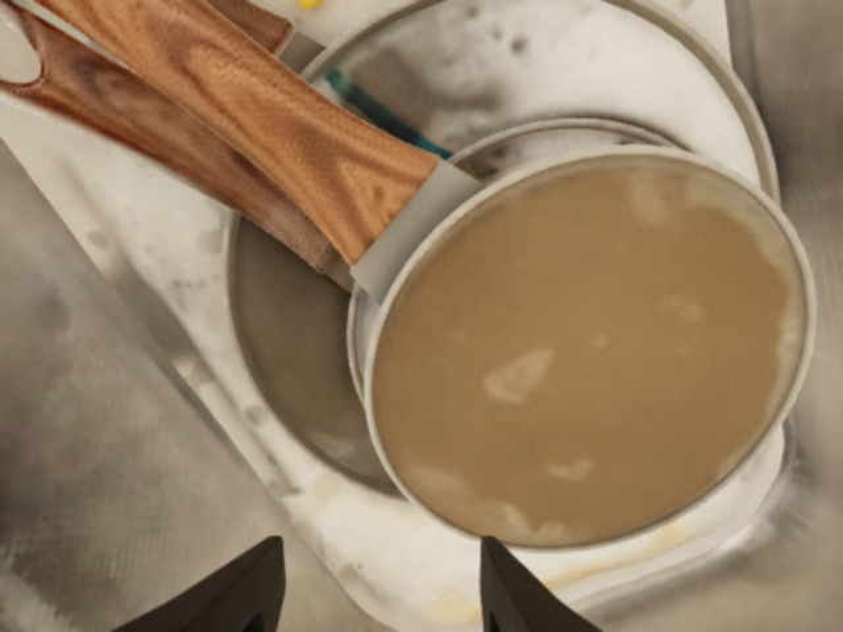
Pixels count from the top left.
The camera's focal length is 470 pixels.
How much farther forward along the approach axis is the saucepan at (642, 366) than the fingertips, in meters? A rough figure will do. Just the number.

0.08

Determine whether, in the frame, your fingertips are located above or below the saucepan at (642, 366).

below

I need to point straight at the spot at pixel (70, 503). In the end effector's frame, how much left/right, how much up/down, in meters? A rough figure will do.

0.12 left and 0.03 down

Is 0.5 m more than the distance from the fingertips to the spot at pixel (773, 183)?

yes

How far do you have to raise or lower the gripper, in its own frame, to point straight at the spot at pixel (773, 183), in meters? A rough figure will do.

0.09 up

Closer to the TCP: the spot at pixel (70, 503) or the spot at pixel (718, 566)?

spot at pixel (70, 503)

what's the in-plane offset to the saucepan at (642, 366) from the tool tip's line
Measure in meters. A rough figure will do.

0.09 right and 0.02 up

